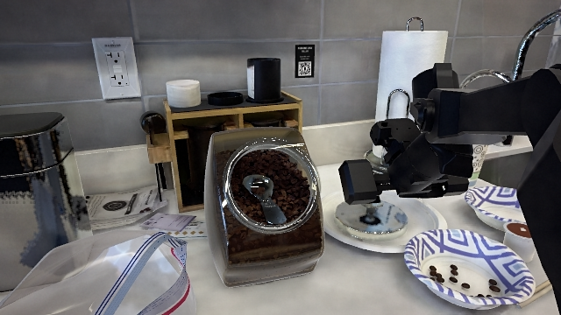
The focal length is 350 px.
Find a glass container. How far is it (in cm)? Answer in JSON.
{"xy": [244, 258], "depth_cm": 41.9}
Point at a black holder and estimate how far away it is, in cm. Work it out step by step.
Position in the image: (264, 68)
Edge pixels: (247, 80), (281, 80)
Apparent size = 281 - 247 = 34 px
Actual size ≈ 6.8 cm
Distance from the camera = focal length * actual size / apparent size = 350 * 6.8 / 34 = 70.0 cm
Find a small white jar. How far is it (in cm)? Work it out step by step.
Position in the image: (179, 90)
Edge pixels: (167, 93), (199, 93)
Apparent size = 199 - 167 = 32 px
Actual size ≈ 5.9 cm
Distance from the camera = focal length * actual size / apparent size = 350 * 5.9 / 32 = 64.5 cm
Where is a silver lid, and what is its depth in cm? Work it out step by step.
Position in the image: (360, 227)
Edge pixels: (334, 220), (408, 220)
Apparent size = 408 - 334 = 74 px
Actual size ≈ 12.6 cm
Distance from the camera = focal length * actual size / apparent size = 350 * 12.6 / 74 = 59.6 cm
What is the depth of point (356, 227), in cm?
58.3
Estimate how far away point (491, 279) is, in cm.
47.1
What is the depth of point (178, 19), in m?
0.69
